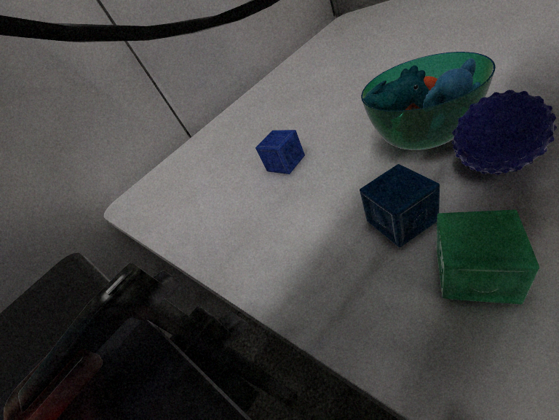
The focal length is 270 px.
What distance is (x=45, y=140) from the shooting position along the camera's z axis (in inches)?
21.59

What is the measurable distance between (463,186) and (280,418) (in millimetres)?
795

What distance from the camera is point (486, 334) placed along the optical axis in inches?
8.19

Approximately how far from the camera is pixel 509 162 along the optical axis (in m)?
0.27

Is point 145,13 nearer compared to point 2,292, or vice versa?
point 2,292

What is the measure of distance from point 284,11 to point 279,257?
3.185 ft

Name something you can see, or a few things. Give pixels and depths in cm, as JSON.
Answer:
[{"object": "green cube", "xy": [480, 245], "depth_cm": 20.4}, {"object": "dark blue cube", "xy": [398, 205], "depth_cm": 25.8}]

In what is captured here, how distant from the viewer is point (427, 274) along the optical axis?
0.26 meters

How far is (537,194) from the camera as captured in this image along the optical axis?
10.68 inches

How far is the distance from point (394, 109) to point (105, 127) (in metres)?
0.62

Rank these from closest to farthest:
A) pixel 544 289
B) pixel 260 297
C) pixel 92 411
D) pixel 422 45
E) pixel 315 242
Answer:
1. pixel 92 411
2. pixel 544 289
3. pixel 260 297
4. pixel 315 242
5. pixel 422 45

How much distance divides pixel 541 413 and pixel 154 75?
0.84 metres

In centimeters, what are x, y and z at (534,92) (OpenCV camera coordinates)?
(35.7, -16.4, 37.6)

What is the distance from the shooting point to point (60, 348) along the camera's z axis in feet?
0.52

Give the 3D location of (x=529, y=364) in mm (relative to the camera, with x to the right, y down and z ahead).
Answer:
(175, 108, 187)

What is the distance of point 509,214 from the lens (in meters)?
0.21

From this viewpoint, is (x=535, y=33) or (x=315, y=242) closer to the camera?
(x=315, y=242)

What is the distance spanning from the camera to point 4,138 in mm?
505
